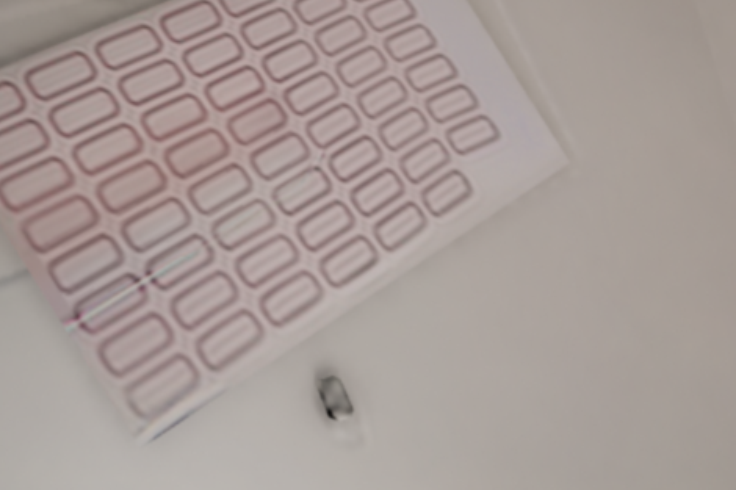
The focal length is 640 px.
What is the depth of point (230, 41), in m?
0.228
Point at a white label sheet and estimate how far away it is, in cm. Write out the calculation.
Pixel: (404, 119)
Edge pixels: (164, 2), (355, 305)
Size in pixels = √((355 - 164)² + (305 - 2)²) = 358 px
Actual size ≈ 12.4 cm
Depth = focal length × actual size / size in pixels = 640 × 12.4 / 358 = 22.2 cm
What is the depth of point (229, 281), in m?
0.205
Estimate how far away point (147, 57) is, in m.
0.217
